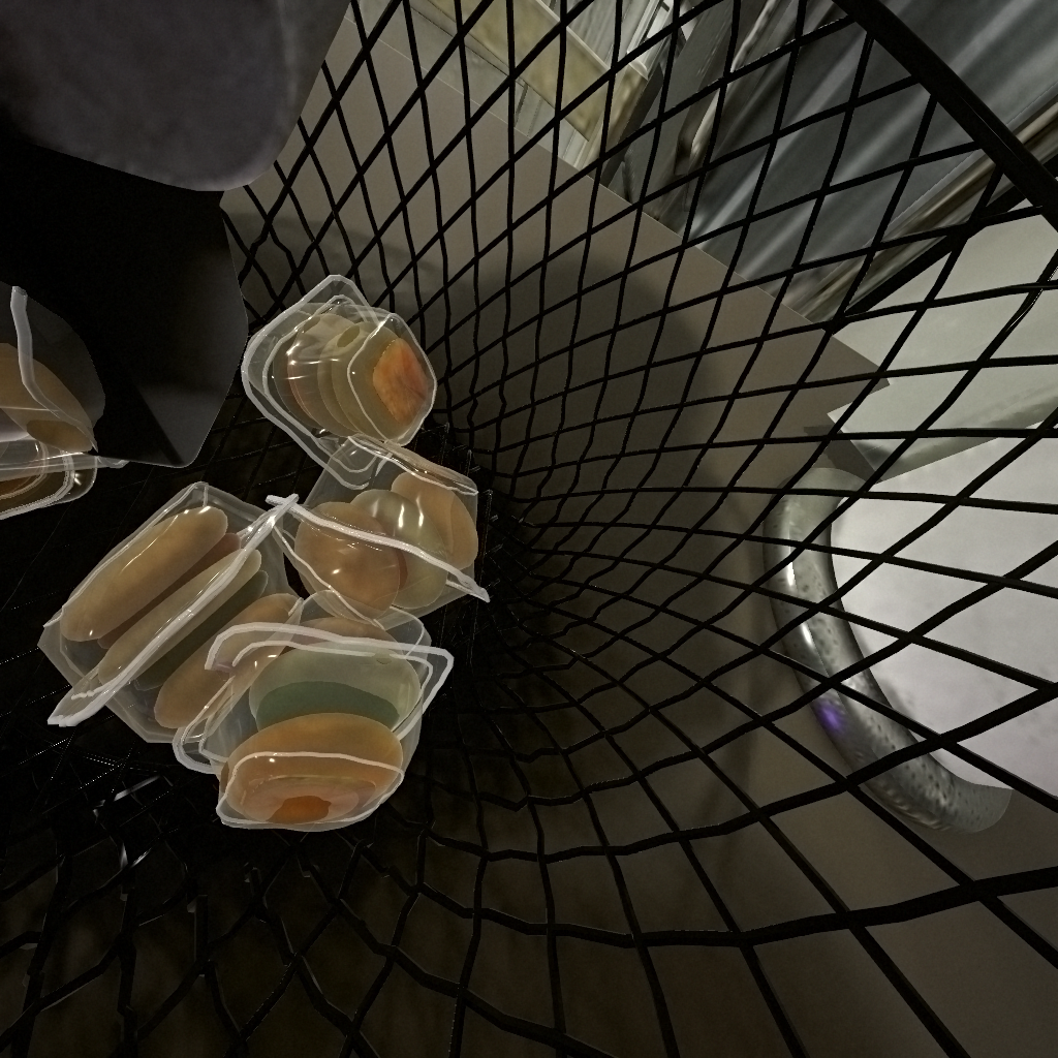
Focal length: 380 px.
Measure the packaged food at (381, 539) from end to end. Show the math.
Real size: about 3.5 cm
Opposite edges: (371, 437), (390, 617)
Apparent size = sqrt((390 - 371)^2 + (617 - 437)^2) = 181 px
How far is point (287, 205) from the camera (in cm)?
13.1
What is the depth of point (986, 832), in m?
0.18
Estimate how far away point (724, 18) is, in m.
0.63
